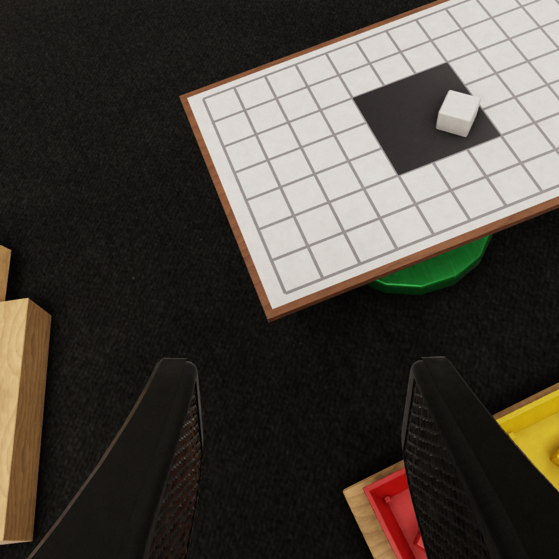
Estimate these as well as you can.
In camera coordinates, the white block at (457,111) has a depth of 9.8 in.
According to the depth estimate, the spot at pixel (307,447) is 11.9 in from the camera.
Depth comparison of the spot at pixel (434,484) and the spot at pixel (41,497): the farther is the spot at pixel (41,497).
